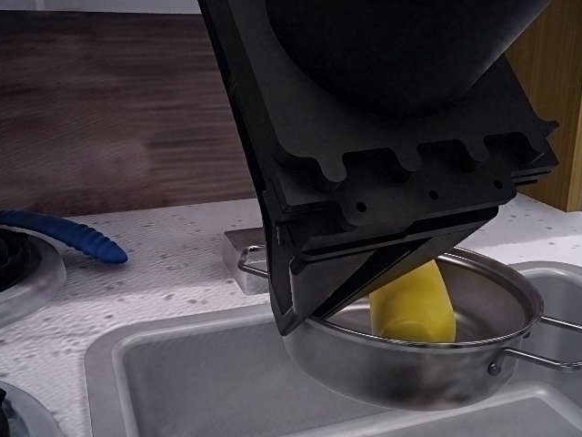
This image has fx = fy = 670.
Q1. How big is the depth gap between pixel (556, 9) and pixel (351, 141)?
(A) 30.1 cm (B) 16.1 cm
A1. A

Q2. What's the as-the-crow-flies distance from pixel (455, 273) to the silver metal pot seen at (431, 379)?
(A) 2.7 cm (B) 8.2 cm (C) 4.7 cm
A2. B

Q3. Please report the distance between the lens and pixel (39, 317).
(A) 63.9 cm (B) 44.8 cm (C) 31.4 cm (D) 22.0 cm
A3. C

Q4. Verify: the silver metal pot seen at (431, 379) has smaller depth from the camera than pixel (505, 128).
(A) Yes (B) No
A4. B

